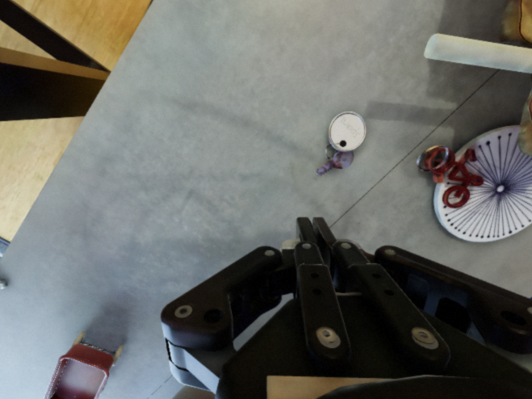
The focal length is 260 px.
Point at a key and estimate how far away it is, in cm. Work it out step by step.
Location: (344, 132)
Opposite edges: (337, 168), (352, 111)
Span in pixels = √((352 - 337)² + (168 - 111)²) = 59 px
True span ≈ 4.6 cm
Depth = focal length · true span / span in pixels = 260 · 4.6 / 59 = 20.3 cm
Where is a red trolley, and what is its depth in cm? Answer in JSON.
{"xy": [82, 378], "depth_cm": 28.2}
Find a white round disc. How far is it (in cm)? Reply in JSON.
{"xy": [513, 197], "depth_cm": 22.6}
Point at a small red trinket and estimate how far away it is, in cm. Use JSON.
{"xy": [469, 153], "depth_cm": 20.7}
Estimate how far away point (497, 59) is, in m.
0.139
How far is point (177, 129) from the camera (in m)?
0.212
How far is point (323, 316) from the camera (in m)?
0.077
